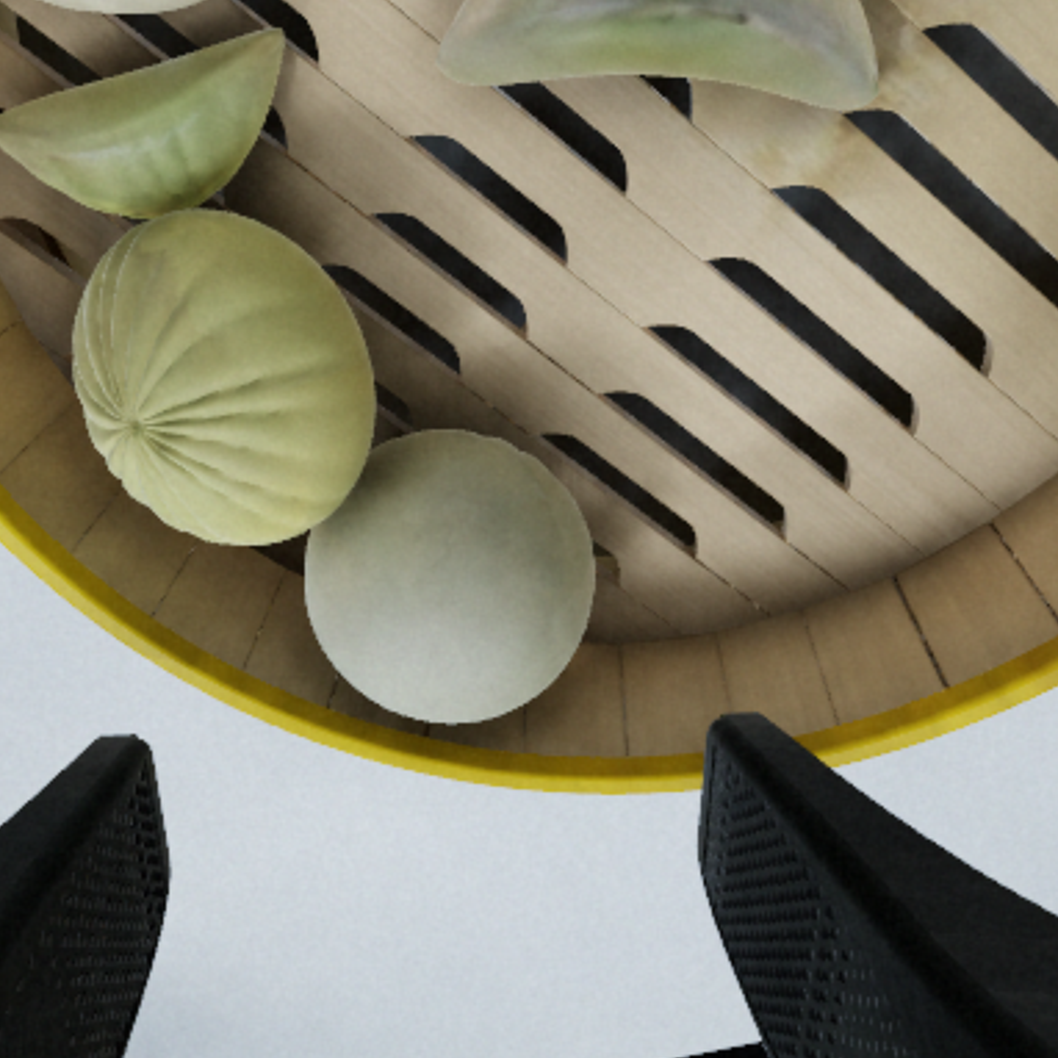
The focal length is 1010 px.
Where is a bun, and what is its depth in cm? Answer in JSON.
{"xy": [455, 607], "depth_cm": 15.4}
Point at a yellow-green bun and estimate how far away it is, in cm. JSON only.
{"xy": [247, 353], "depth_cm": 14.1}
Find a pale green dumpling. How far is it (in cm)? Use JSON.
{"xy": [782, 20], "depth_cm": 12.0}
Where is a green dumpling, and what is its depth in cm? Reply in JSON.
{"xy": [134, 120], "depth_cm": 14.3}
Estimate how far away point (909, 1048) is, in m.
0.07
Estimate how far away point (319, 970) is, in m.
0.32
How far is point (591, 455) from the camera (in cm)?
21.1
